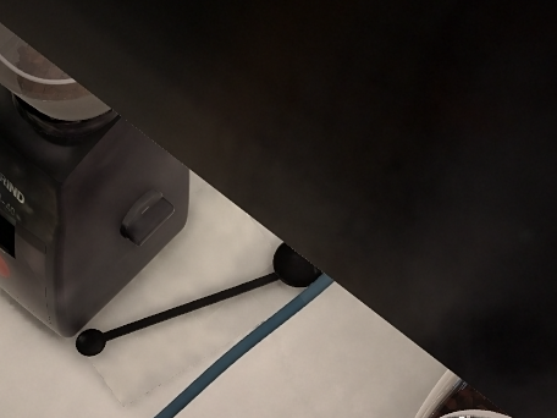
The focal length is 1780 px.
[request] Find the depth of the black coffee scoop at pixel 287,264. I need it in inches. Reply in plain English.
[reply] Looking through the camera, the black coffee scoop at pixel 287,264 is about 53.2 inches away.
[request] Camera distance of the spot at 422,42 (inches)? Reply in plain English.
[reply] In camera coordinates, the spot at 422,42 has a depth of 20.2 inches.
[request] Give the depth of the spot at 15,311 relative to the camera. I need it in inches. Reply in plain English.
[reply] From where the picture was taken, the spot at 15,311 is about 52.2 inches away.
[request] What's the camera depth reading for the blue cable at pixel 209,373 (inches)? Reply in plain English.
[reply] The scene depth at the blue cable at pixel 209,373 is 44.6 inches.
